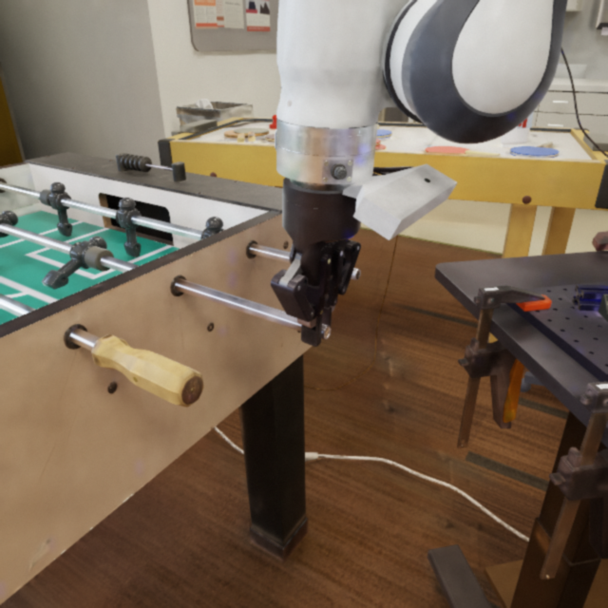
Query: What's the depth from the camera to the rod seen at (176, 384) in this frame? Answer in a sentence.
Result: It's about 44.6 centimetres away.
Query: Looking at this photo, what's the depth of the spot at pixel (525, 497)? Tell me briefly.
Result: Roughly 137.4 centimetres from the viewpoint.
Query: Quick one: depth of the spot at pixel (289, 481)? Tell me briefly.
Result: Estimated at 112.8 centimetres.
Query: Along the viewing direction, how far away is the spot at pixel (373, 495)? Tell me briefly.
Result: About 138.5 centimetres from the camera.
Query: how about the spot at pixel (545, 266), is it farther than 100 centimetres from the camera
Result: nope
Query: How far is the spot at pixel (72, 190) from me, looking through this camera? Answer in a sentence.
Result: The camera is 109.9 centimetres from the spot at pixel (72, 190).
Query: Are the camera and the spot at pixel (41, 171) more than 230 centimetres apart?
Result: nope
